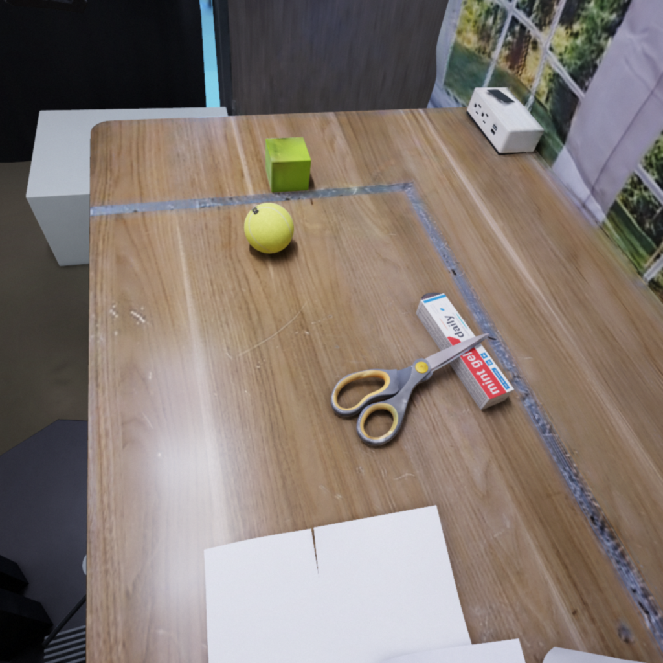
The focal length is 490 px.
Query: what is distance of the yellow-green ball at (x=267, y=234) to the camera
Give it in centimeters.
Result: 60 cm.
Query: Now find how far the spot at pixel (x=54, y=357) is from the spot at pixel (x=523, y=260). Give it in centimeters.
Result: 139 cm.
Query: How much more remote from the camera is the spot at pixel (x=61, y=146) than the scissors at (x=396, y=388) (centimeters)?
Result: 109 cm.
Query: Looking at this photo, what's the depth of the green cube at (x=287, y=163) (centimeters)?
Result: 69 cm.
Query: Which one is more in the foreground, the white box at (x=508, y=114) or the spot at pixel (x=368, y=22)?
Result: The white box at (x=508, y=114).
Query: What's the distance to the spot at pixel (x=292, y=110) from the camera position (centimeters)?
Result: 209 cm.
